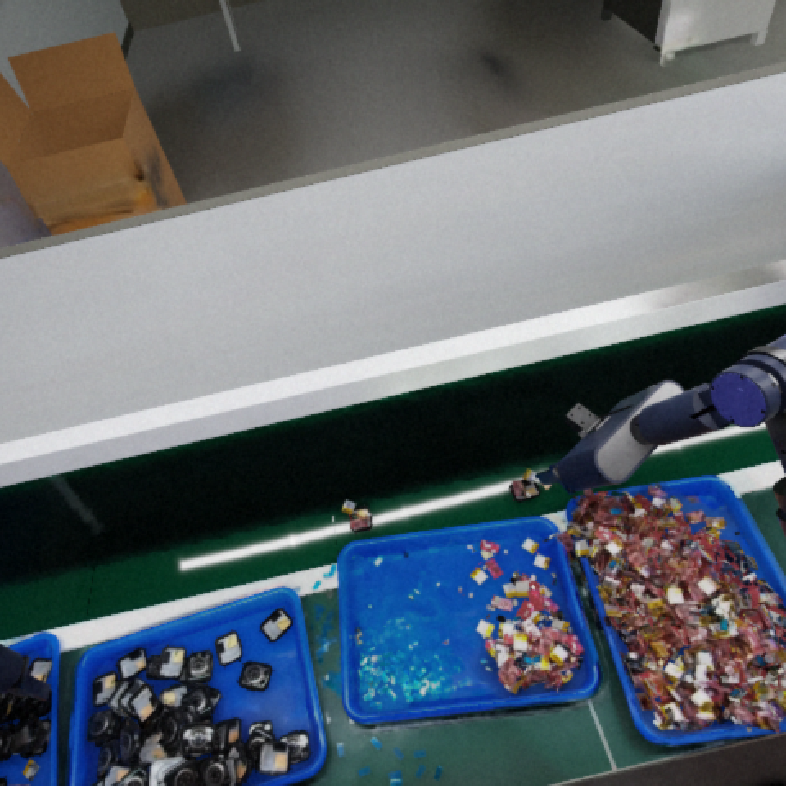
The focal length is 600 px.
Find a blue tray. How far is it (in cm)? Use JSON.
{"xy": [388, 575], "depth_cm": 89.6}
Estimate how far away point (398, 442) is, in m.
1.06
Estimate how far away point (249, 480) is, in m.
1.06
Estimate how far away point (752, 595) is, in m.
0.77
